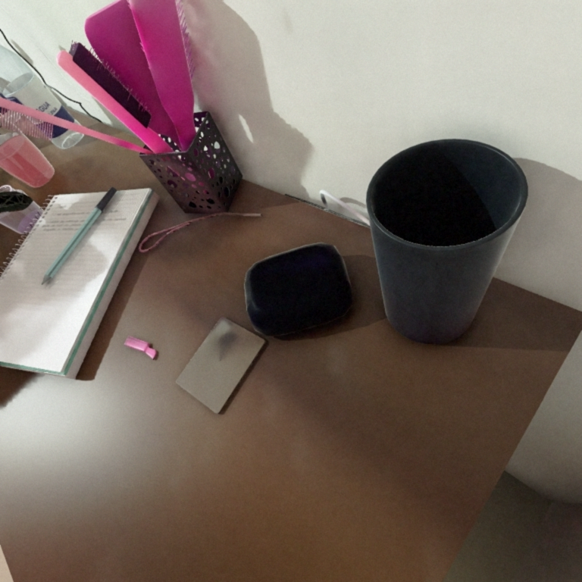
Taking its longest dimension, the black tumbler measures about 15.0cm.
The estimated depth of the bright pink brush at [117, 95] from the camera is 33.5cm.
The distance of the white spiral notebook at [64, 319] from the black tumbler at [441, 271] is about 43.2cm.
